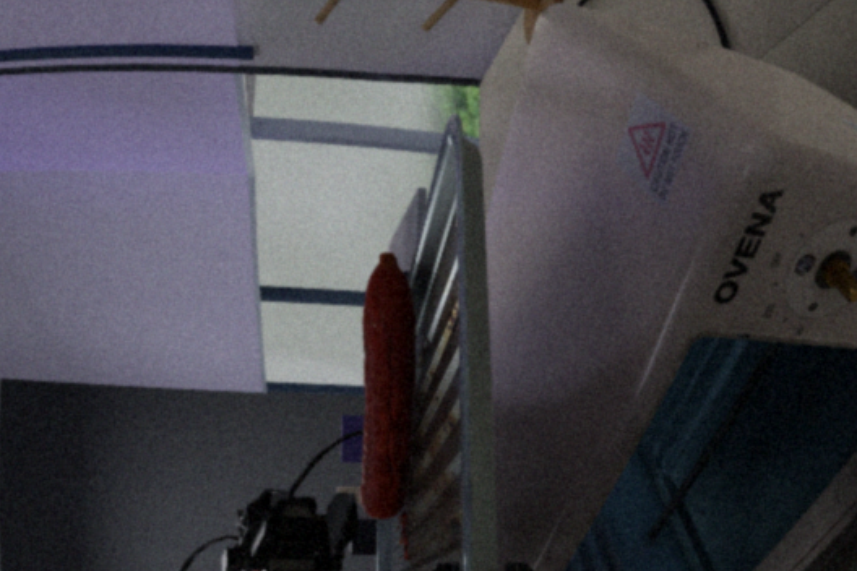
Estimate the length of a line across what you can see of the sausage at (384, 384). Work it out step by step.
Real size ≈ 1.7 cm
Edges: (363, 384), (415, 385)
Apparent size = √((415 - 363)² + (385 - 384)²) = 52 px
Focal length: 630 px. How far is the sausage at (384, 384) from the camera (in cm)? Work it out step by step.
Distance from the camera = focal length × real size / apparent size = 630 × 1.7 / 52 = 20.6 cm
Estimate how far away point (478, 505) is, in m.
0.100
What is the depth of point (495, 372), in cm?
29.2
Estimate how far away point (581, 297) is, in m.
0.206
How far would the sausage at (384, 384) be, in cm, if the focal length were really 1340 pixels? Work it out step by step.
Distance from the camera = focal length × real size / apparent size = 1340 × 1.7 / 52 = 43.8 cm
